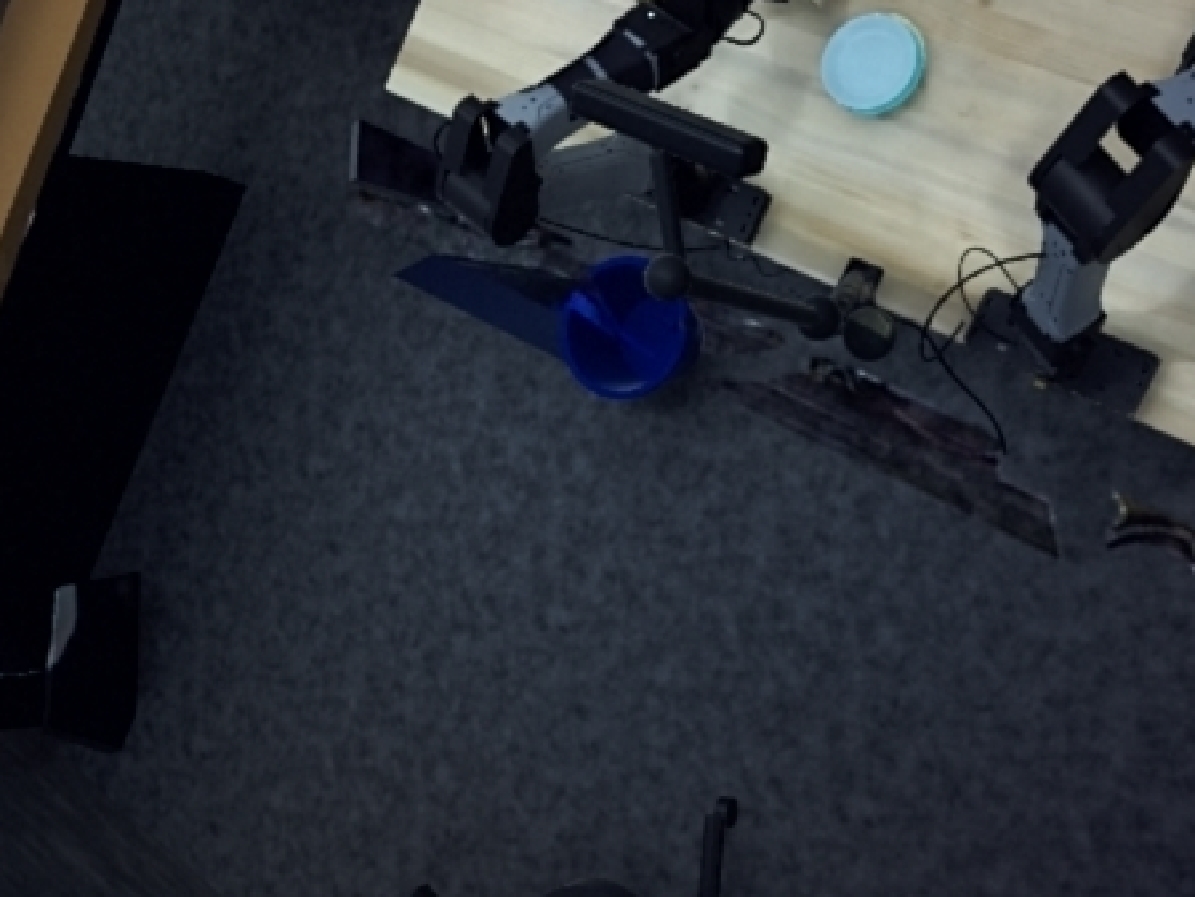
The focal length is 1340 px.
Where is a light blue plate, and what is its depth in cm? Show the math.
Pixel: (882, 70)
Opposite edges: (833, 98), (904, 27)
Size in the image = √((904 − 833)² + (98 − 27)²) = 100 px
Real size ≈ 11.3 cm
Depth = focal length × real size ÷ size in the image = 1340 × 11.3 ÷ 100 = 151.4 cm
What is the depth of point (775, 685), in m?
2.47
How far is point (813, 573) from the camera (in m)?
2.45
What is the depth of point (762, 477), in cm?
251.5
